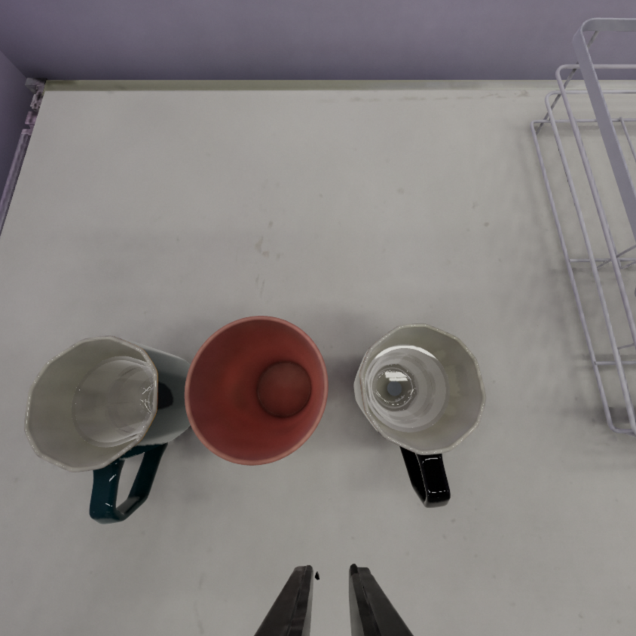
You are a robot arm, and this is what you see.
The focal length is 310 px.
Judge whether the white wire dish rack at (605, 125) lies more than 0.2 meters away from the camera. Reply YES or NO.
YES.
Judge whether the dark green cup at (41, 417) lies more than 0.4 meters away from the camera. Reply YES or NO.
NO.
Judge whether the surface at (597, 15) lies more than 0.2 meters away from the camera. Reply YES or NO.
YES.
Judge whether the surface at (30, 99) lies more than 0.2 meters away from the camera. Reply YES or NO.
YES.
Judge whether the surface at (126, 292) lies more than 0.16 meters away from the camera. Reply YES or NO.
YES.
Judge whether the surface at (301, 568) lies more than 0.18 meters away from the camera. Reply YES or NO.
NO.
